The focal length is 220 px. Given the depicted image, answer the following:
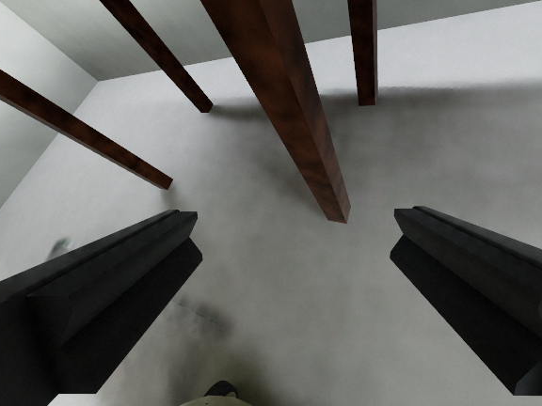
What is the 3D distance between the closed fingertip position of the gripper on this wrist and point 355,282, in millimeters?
696

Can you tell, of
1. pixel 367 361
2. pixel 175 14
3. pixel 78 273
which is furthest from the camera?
pixel 175 14

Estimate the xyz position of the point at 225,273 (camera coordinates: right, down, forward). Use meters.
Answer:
(-0.178, 0.287, 0.919)

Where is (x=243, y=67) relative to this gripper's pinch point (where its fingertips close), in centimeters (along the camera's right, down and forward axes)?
(-4.8, -19.9, 21.0)

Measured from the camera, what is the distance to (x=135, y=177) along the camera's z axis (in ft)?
4.887

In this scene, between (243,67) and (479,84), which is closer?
(243,67)

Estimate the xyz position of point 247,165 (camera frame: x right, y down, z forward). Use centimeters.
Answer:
(-11.3, -18.4, 112.2)

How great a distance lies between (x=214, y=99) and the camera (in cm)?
150.3

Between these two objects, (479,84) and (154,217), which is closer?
(154,217)

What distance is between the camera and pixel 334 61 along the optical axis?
3.854ft

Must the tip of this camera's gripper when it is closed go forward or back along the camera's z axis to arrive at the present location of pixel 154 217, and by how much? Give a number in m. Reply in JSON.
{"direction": "back", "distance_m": 0.022}

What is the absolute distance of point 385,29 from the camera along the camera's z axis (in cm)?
111.6

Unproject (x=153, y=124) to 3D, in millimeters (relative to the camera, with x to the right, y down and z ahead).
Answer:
(-836, -568, 1687)

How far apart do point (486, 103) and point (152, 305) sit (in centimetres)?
113.1

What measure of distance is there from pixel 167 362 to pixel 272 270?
0.519 m

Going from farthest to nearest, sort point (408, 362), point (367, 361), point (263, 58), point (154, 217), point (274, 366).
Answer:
1. point (274, 366)
2. point (367, 361)
3. point (408, 362)
4. point (263, 58)
5. point (154, 217)

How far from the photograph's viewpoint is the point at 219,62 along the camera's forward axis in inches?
66.23

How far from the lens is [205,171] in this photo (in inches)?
48.56

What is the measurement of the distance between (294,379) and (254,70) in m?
0.801

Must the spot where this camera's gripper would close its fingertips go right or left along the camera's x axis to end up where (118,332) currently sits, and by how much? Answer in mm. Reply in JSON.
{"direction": "left", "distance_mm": 46}

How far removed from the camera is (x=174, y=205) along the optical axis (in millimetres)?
1223

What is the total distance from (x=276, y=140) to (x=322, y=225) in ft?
1.680

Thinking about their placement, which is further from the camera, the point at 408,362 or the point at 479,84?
the point at 479,84

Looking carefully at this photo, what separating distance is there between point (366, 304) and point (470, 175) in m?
0.537

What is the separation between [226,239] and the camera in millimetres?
989

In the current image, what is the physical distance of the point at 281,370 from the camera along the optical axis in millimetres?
691

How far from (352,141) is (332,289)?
600 millimetres
